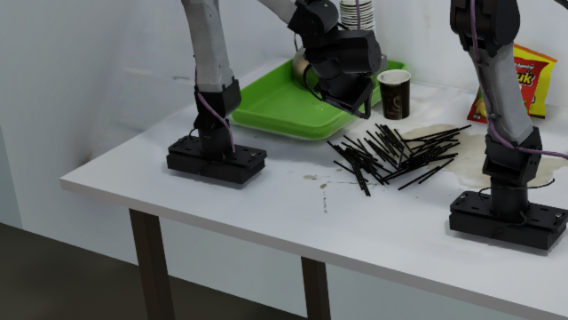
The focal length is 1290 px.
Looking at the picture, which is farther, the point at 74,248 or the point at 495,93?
the point at 74,248

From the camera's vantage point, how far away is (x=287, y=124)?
266.0 cm

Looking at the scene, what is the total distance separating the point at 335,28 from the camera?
233.6 centimetres

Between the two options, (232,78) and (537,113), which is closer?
(232,78)

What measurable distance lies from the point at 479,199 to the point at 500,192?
0.284ft

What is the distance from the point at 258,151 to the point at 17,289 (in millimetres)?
1430

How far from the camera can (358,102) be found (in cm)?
236.2

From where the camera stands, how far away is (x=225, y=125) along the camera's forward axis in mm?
2390

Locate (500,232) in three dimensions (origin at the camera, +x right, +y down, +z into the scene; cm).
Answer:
(36.4, 12.2, 217.9)

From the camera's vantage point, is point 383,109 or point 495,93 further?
point 383,109

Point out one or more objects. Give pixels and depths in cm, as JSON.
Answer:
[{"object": "paper cup", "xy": [394, 108], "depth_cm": 268.3}]

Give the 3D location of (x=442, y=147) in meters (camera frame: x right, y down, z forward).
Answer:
(0.312, -0.025, 2.549)

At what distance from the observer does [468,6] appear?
2013 mm

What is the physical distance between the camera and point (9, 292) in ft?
12.067

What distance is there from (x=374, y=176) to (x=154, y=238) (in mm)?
513

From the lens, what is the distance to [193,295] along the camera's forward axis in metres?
3.565

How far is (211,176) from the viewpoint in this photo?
2.505 m

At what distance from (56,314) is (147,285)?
0.891m
